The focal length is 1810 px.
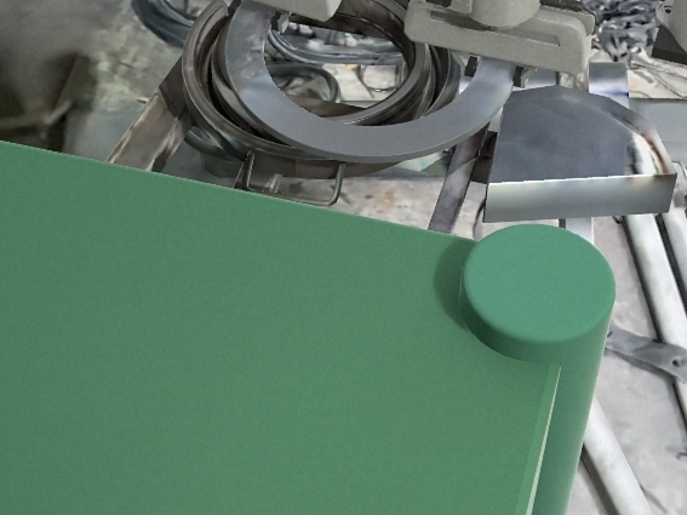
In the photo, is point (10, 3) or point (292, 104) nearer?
point (292, 104)

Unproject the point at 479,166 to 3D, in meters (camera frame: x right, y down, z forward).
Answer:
(0.156, -0.105, 2.094)

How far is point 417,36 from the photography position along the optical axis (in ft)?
6.49

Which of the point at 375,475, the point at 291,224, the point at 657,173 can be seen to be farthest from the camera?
the point at 657,173

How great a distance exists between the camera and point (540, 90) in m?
2.06

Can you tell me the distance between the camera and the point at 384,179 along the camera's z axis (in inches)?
122.33

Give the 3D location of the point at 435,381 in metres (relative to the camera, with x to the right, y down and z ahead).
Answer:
(0.068, 0.092, 1.343)

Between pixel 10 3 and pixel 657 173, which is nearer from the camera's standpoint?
pixel 657 173

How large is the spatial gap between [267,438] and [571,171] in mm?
769

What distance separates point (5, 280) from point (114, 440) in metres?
0.18

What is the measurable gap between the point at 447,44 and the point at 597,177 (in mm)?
218

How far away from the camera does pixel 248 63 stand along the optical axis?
201.9cm

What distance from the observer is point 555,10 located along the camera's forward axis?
75.03 inches

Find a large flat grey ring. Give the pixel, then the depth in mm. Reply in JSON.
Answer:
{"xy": [265, 102], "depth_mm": 1982}

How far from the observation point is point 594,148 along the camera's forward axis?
2.00m

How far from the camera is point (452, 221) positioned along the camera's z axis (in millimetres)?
2010

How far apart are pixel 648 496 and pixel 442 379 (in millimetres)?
1447

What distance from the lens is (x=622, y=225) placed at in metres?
3.05
